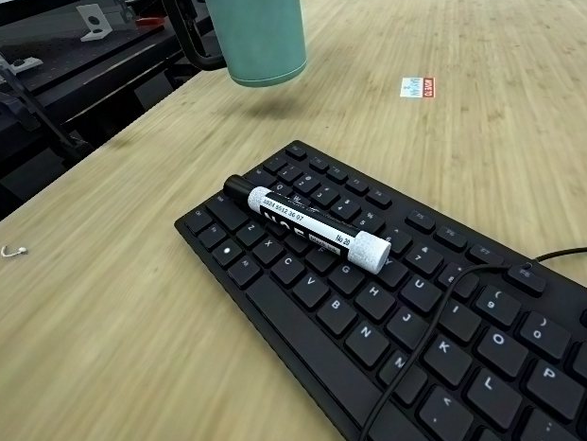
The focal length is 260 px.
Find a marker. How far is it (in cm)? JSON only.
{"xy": [353, 251], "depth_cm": 13.6}
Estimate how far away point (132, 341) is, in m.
0.160
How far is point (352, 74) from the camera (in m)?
0.369
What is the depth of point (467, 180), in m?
0.213
